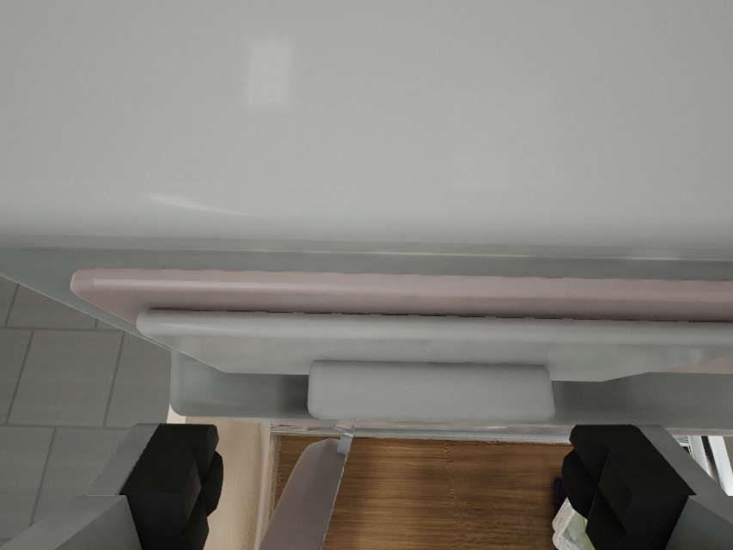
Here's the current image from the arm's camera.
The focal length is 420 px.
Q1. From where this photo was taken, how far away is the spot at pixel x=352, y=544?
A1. Roughly 0.443 m.

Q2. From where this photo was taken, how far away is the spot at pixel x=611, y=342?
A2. Roughly 0.067 m.

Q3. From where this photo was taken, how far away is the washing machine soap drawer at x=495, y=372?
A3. Roughly 0.085 m.

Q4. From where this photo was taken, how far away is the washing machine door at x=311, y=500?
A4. Roughly 0.197 m.

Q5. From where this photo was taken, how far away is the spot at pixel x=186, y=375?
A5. Roughly 0.127 m.

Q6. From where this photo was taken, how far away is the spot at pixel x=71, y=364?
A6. Roughly 1.330 m.

